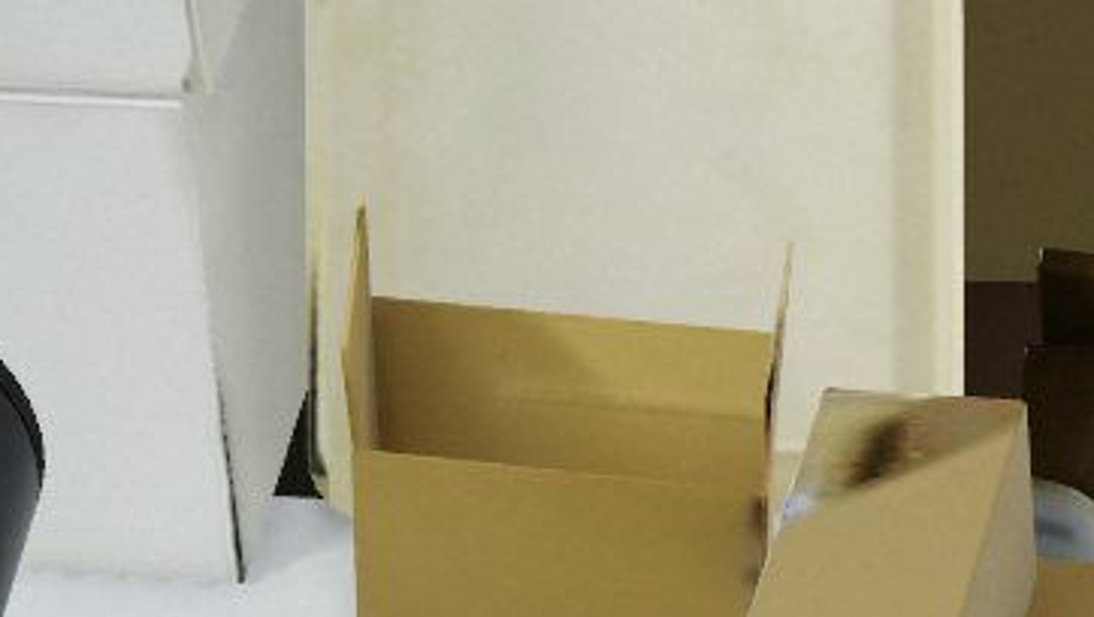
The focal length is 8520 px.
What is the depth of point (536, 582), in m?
3.050
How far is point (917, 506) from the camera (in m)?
2.821
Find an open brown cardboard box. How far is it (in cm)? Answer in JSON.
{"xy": [648, 452], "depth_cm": 308.8}
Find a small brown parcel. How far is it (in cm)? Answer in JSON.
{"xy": [923, 530], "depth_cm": 281.1}
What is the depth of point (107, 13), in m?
2.996
